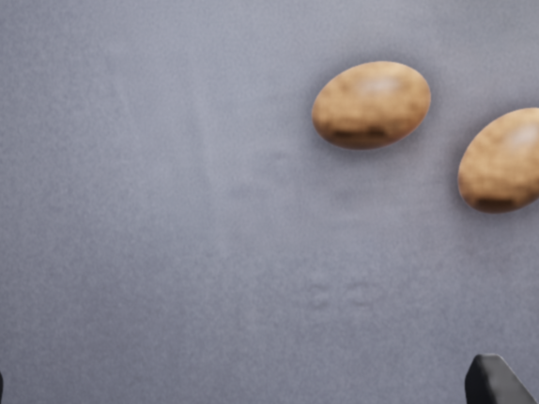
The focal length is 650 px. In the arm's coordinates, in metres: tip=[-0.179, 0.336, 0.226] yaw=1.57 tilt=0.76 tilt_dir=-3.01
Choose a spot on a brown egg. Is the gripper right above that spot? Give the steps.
Brown egg: at (518, 150)
Going straight down, the gripper lands at: (297, 240)
Offset right in the image ≈ 0.105 m
Offset up in the image ≈ 0.048 m
Image right, in the arm's axes = (cos(yaw), sin(yaw)) = (cos(1.57), sin(1.57)) = (0.001, 1.000)
Image up, in the arm's axes = (-sin(yaw), cos(yaw)) = (-1.000, 0.001)
Move = offset right × image right + offset up × image up = 0.105 × (0.001, 1.000) + 0.048 × (-1.000, 0.001) = (-0.048, 0.105) m
Target = tip + move = (-0.179, 0.336) + (-0.048, 0.105) = (-0.227, 0.441) m
Distance to move = √((-0.048)² + 0.105²) = 0.115 m
Lined up (within 0.02 m)? 0.115 ≥ 0.02, so no
